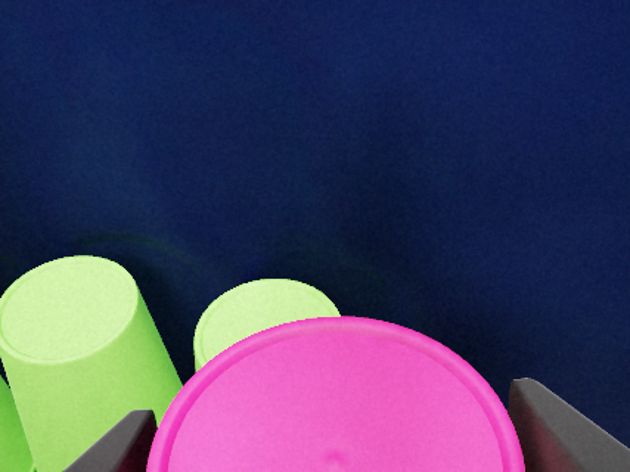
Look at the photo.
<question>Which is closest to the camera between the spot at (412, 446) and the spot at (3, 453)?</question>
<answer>That's the spot at (412, 446).</answer>
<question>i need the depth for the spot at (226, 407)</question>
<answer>About 103 millimeters.</answer>
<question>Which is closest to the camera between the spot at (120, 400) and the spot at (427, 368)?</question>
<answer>That would be the spot at (427, 368).</answer>
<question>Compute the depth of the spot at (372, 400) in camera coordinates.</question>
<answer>Roughly 103 millimeters from the viewpoint.</answer>
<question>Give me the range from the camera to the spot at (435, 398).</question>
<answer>About 103 millimeters from the camera.</answer>
